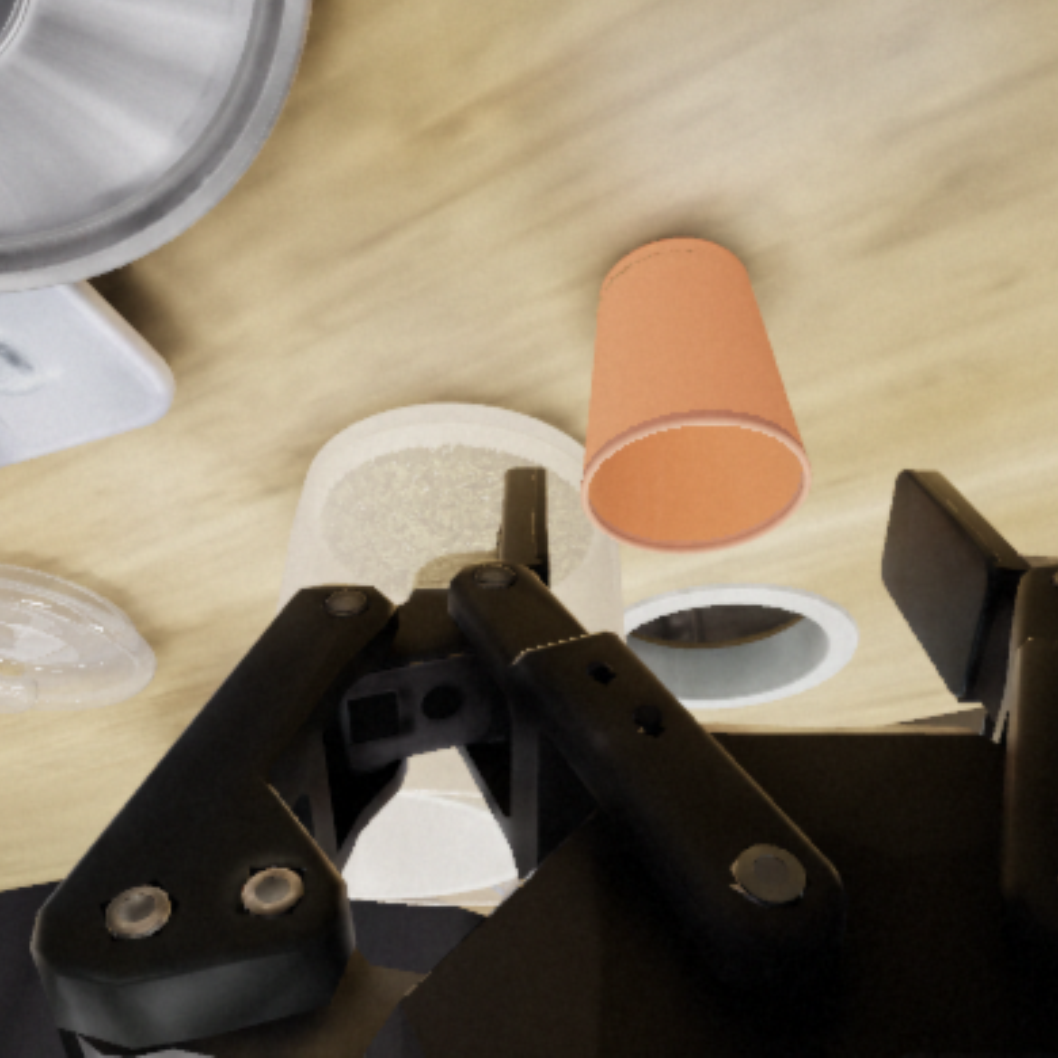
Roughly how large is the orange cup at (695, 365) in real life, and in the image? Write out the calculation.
Physical size ≈ 6.1 cm
Edges: (695, 238), (695, 552)
Size in pixels = 552 − 238 = 314 px
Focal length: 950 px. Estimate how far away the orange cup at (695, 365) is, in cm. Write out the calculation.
Distance = focal length × physical size ÷ size in pixels = 950 × 6.1 ÷ 314 = 18.5 cm
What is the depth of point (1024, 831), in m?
0.077
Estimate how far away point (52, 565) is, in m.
0.294
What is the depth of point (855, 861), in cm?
8.2
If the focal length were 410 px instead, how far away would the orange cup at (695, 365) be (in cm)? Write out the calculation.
Distance = focal length × physical size ÷ size in pixels = 410 × 6.1 ÷ 314 = 8.0 cm
